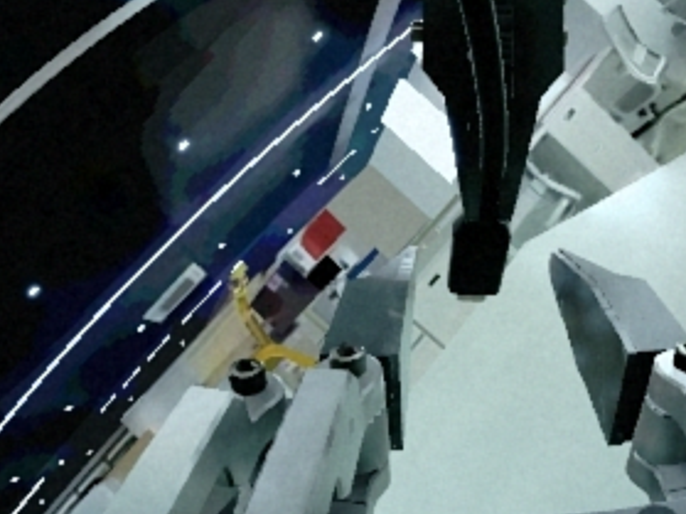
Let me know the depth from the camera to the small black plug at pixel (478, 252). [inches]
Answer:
4.7
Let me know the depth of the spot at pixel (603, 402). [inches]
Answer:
3.2
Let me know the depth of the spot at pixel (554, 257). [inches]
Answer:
4.8
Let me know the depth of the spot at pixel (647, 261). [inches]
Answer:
15.2
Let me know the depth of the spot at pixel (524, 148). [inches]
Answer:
4.1
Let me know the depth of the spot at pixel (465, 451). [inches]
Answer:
17.5
